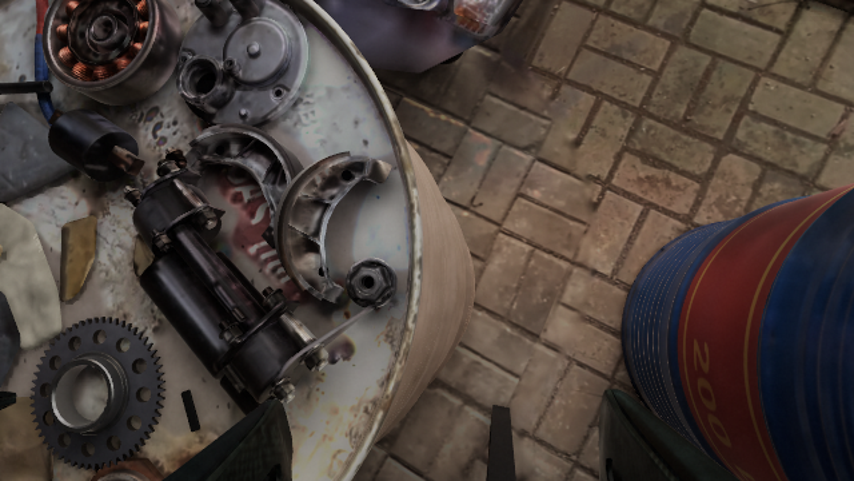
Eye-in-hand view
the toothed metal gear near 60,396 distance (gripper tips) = 41.7 cm
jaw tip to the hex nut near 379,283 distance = 23.7 cm
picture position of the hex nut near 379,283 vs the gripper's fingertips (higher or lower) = higher
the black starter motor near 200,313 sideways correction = 16.9 cm to the left
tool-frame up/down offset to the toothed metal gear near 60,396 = 20.1 cm down
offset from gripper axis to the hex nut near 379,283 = 4.1 cm to the left, 9.7 cm down
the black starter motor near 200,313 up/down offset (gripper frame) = 11.8 cm down
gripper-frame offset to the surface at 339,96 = 8.2 cm to the left, 1.3 cm up, 32.5 cm forward
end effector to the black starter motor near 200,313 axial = 20.5 cm
